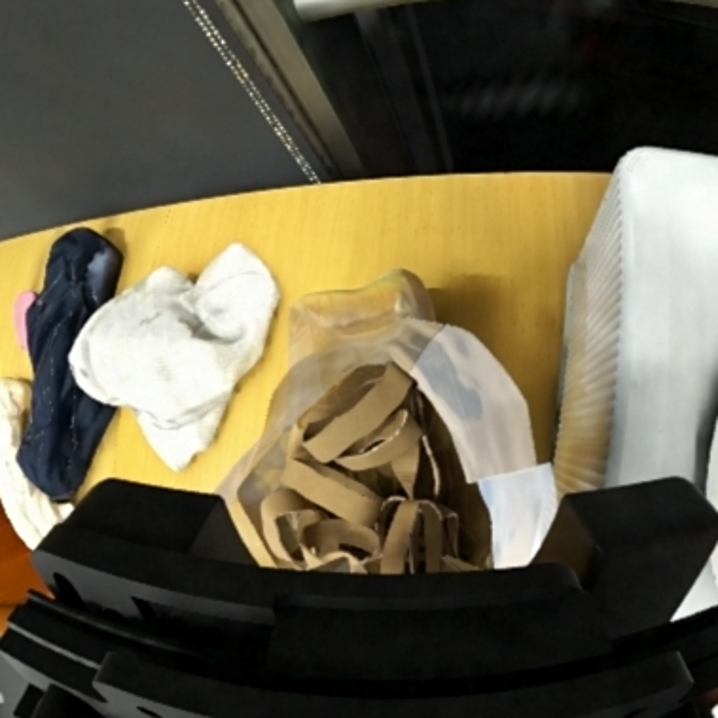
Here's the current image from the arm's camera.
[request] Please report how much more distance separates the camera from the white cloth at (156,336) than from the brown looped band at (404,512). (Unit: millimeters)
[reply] About 209 mm.
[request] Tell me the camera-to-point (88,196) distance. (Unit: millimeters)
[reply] About 580 mm.
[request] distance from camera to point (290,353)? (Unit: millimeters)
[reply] About 202 mm.
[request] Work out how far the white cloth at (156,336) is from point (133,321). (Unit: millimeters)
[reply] About 34 mm.
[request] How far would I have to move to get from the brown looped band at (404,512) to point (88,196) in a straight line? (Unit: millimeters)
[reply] About 700 mm.
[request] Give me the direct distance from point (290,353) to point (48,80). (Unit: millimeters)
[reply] About 444 mm.
